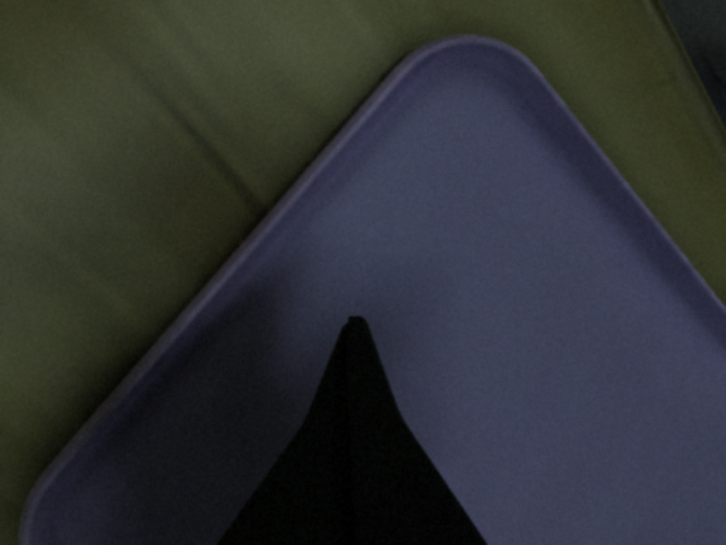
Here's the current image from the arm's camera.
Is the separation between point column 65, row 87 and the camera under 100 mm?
No

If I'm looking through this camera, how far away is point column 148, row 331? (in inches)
Approx. 7.5 in

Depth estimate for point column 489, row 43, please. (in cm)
Approx. 19.7 cm

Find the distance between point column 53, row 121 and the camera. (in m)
Approx. 0.172 m

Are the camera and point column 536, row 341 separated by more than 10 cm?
Yes

